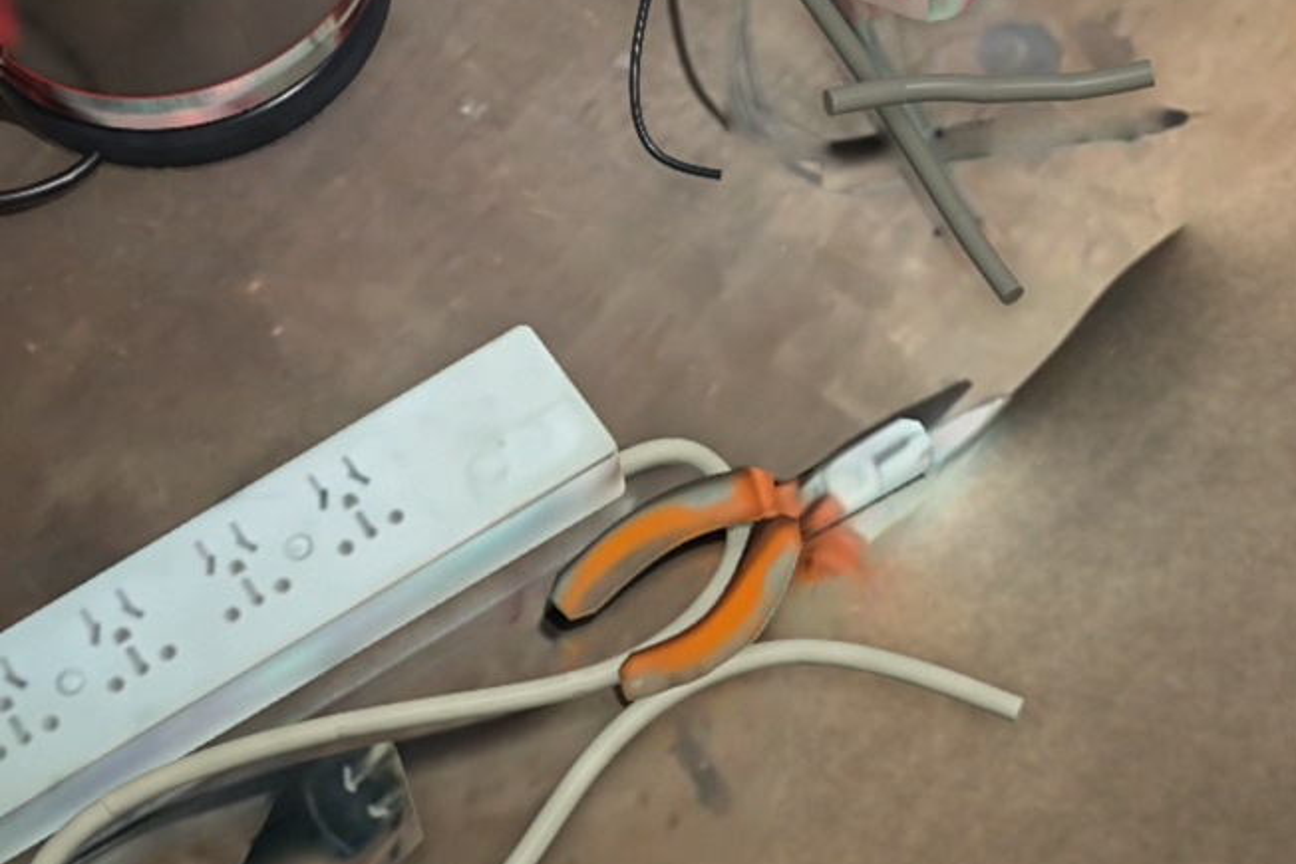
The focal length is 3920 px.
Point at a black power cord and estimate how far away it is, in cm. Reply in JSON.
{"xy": [362, 793], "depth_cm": 127.3}
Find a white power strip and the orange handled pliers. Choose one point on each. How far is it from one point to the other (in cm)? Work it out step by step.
White power strip: at (324, 513), depth: about 131.2 cm
Orange handled pliers: at (585, 592), depth: about 130.5 cm
Difference in the image plane: about 9.1 cm
Depth difference = 131.2 - 130.5 = 0.7 cm
Distance = sqrt(difference in the image plane^2 + depth difference^2) = sqrt(9.1^2 + 0.7^2) = 9.1 cm
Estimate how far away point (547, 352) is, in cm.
133.6
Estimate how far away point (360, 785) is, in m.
1.274
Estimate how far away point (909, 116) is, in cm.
140.0
